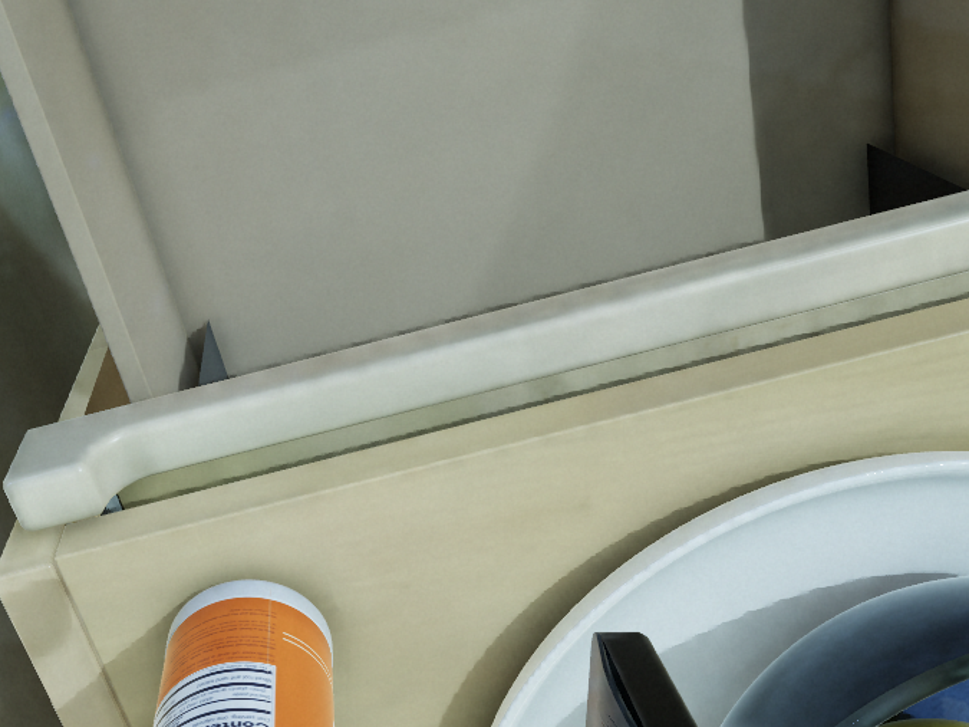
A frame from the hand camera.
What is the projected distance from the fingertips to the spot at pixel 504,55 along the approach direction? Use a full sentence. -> Along the gripper's pointing direction, the spot at pixel 504,55 lies ahead of the fingertips by 31.2 centimetres.
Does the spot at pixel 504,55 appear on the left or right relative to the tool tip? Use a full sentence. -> The lateral correction needed for the spot at pixel 504,55 is to the right.
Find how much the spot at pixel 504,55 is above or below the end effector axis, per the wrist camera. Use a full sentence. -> In the tool frame, the up-or-down offset from the tool line to the spot at pixel 504,55 is 8.8 centimetres up.
